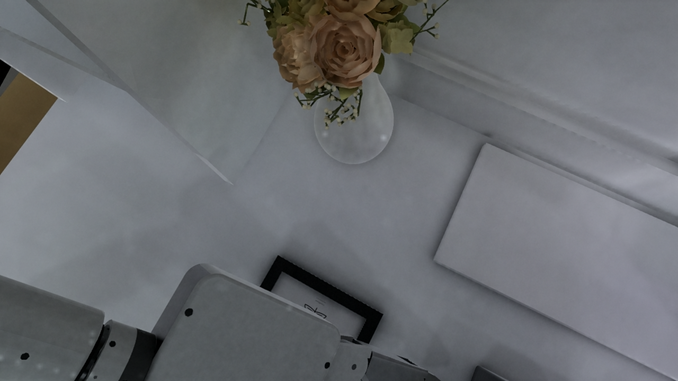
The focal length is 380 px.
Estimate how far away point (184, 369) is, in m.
0.239
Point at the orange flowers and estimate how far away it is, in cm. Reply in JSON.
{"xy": [341, 28], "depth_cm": 27.3}
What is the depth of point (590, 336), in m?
0.461
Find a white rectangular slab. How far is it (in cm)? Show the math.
Position in the image: (521, 220)
Opposite edges: (553, 320), (611, 197)
Size in pixels = sqrt((611 - 553)^2 + (320 - 197)^2) = 136 px
Real size: about 18.2 cm
Distance = focal length * real size / size in pixels = 380 * 18.2 / 136 = 50.9 cm
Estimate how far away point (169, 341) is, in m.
0.234
